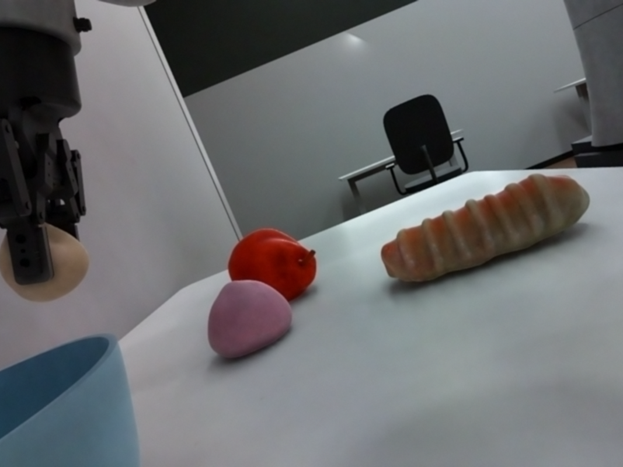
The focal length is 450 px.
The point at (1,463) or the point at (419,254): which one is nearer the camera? point at (1,463)
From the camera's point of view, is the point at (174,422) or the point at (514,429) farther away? point at (174,422)
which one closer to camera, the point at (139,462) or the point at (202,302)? point at (139,462)
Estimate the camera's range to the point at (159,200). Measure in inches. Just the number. 37.3
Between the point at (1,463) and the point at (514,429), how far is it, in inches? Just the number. 5.6
